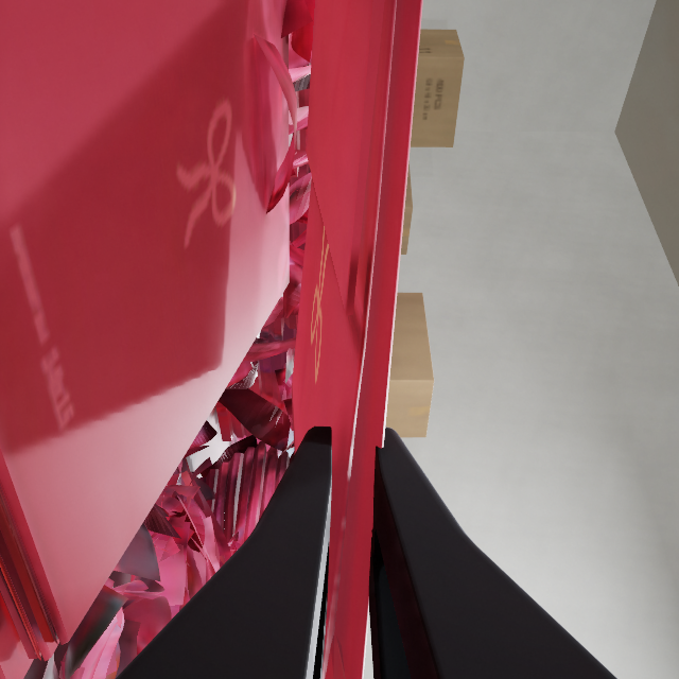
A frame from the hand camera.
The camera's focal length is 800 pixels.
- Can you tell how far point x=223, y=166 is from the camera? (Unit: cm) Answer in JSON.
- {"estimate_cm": 20.3}
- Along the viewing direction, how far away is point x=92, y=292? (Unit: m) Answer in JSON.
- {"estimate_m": 0.152}
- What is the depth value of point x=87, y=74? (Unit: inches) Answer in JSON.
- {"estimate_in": 5.4}
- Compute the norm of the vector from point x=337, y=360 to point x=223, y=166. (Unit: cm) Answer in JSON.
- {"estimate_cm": 9.4}
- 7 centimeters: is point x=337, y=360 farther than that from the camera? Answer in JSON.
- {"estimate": true}
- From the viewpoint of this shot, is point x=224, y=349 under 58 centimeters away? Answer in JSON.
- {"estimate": true}
